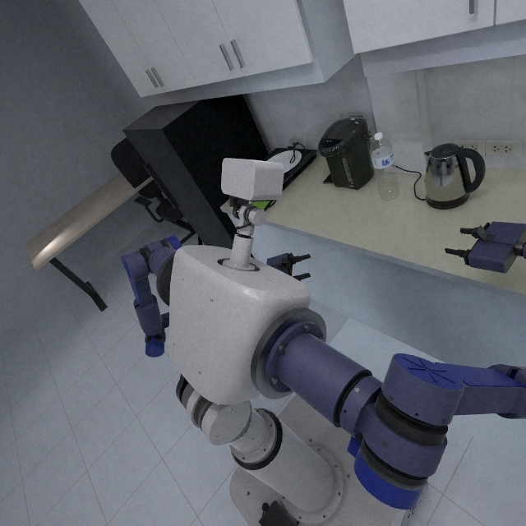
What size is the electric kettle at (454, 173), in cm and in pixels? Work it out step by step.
True size ≈ 22.8 cm
Edge pixels: (454, 144), (454, 203)
Size in the image = 203 - 144 = 59 px
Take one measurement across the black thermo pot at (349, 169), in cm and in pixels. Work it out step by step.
True size ≈ 34.0 cm
Edge pixels: (335, 120), (365, 184)
Size in the image = sqrt((365 - 335)^2 + (184 - 120)^2) = 71 px
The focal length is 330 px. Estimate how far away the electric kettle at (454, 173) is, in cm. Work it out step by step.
Distance from the camera = focal length * true size / size in the image = 330 * 22.8 / 59 = 127.5 cm
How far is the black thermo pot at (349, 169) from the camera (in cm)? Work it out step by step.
Distance from the camera = focal length * true size / size in the image = 330 * 34.0 / 71 = 158.0 cm
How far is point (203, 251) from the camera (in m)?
0.731
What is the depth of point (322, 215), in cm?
163.1
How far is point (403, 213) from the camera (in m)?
1.414
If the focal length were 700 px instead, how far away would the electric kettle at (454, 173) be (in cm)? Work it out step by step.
Distance from the camera = focal length * true size / size in the image = 700 * 22.8 / 59 = 270.5 cm
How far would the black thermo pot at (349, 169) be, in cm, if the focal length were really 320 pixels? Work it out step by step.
Distance from the camera = focal length * true size / size in the image = 320 * 34.0 / 71 = 153.2 cm
